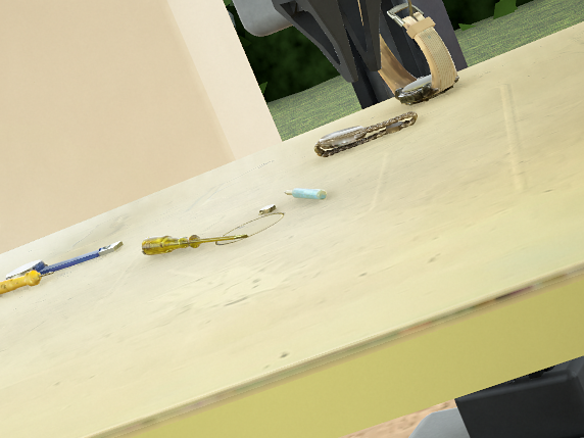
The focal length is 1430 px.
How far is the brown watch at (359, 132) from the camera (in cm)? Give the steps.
True size ≈ 8.4 cm
Edges: (314, 150), (416, 112)
Size in pixels = √((416 − 314)² + (150 − 112)²) = 109 px
Depth = focal length × true size ÷ size in pixels = 1430 × 8.4 ÷ 109 = 110.2 cm
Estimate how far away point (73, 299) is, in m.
1.000
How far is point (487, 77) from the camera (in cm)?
115.6
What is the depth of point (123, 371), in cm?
75.4
